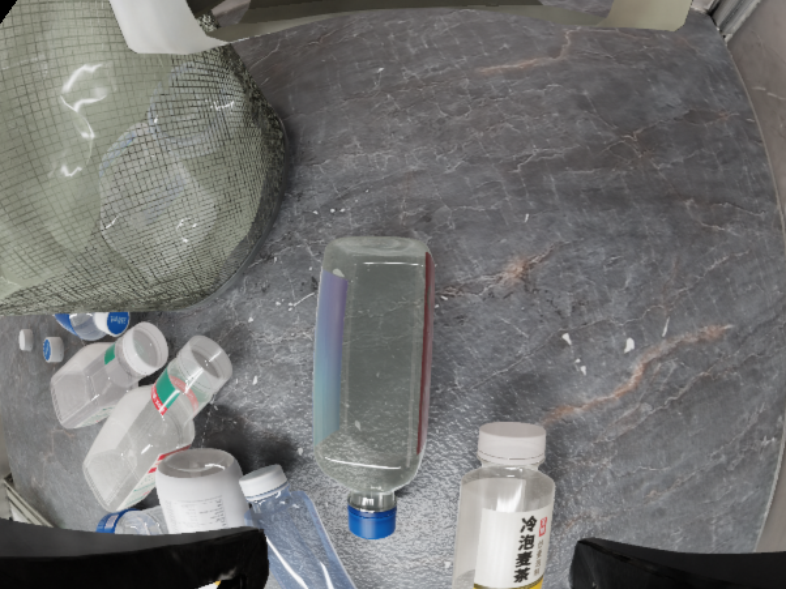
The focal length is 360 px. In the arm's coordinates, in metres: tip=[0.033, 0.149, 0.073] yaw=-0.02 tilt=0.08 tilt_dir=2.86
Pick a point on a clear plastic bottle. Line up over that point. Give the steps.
Clear plastic bottle: at (367, 303)
Spot straight below the gripper: (446, 420)
Gap right in the picture ≈ -0.036 m
Gap up in the picture ≈ 0.072 m
Picture right, in the arm's axes = (cos(yaw), sin(yaw)) = (cos(-0.02), sin(-0.02)) = (1.000, -0.020)
Picture up, in the arm's axes = (-sin(yaw), cos(yaw)) = (0.020, 1.000)
Move = gap right × picture right + gap up × picture up = -0.036 × (1.000, -0.020) + 0.072 × (0.020, 1.000) = (-0.035, 0.073) m
Goal = tip + move = (0.033, 0.149) + (-0.035, 0.073) = (-0.002, 0.222) m
Distance to move = √((-0.035)² + 0.073²) = 0.081 m
Already lined up (within 0.02 m)? 0.081 ≥ 0.02, so no
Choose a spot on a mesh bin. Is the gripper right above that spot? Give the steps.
Mesh bin: at (278, 180)
Spot straight below the gripper: (446, 420)
Gap right in the picture ≈ -0.121 m
Gap up in the picture ≈ 0.170 m
Picture right, in the arm's axes = (cos(yaw), sin(yaw)) = (cos(-0.02), sin(-0.02)) = (1.000, -0.020)
Picture up, in the arm's axes = (-sin(yaw), cos(yaw)) = (0.020, 1.000)
Move = gap right × picture right + gap up × picture up = -0.121 × (1.000, -0.020) + 0.170 × (0.020, 1.000) = (-0.118, 0.172) m
Goal = tip + move = (0.033, 0.149) + (-0.118, 0.172) = (-0.085, 0.321) m
Distance to move = √((-0.118)² + 0.172²) = 0.209 m
Lined up (within 0.02 m)? 0.209 ≥ 0.02, so no
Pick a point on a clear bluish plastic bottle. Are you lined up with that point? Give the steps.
Clear bluish plastic bottle: at (302, 537)
Spot straight below the gripper: (446, 420)
Gap right in the picture ≈ -0.091 m
Gap up in the picture ≈ -0.077 m
Picture right, in the arm's axes = (cos(yaw), sin(yaw)) = (cos(-0.02), sin(-0.02)) = (1.000, -0.020)
Picture up, in the arm's axes = (-sin(yaw), cos(yaw)) = (0.020, 1.000)
Move = gap right × picture right + gap up × picture up = -0.091 × (1.000, -0.020) + (-0.077) × (0.020, 1.000) = (-0.093, -0.075) m
Goal = tip + move = (0.033, 0.149) + (-0.093, -0.075) = (-0.060, 0.074) m
Distance to move = √((-0.093)² + (-0.075)²) = 0.119 m
Lined up (within 0.02 m)? 0.119 ≥ 0.02, so no
